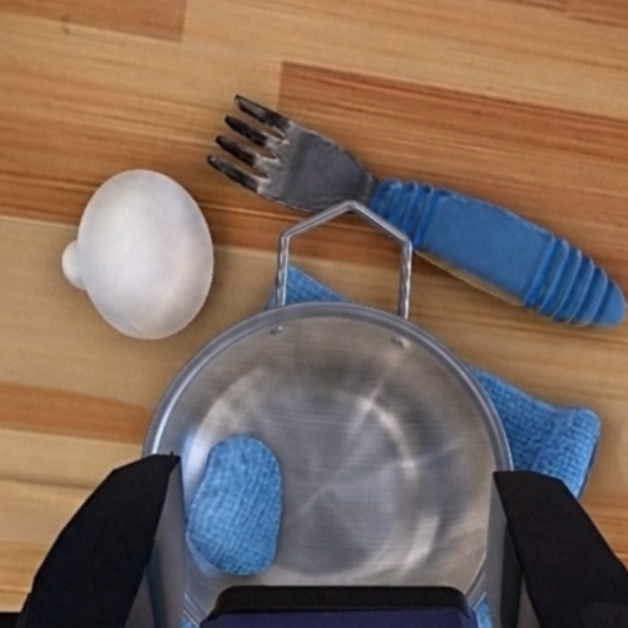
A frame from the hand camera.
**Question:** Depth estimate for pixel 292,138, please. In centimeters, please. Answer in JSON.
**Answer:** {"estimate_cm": 31.3}

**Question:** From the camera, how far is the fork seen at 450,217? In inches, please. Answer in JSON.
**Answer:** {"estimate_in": 11.9}

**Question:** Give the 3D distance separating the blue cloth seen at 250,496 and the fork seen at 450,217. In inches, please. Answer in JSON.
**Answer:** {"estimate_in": 4.0}

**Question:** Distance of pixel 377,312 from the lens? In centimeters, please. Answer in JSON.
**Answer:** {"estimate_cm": 27.0}

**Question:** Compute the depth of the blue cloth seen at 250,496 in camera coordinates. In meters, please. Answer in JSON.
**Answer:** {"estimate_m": 0.279}

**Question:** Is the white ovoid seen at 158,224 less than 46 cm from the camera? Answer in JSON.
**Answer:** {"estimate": true}

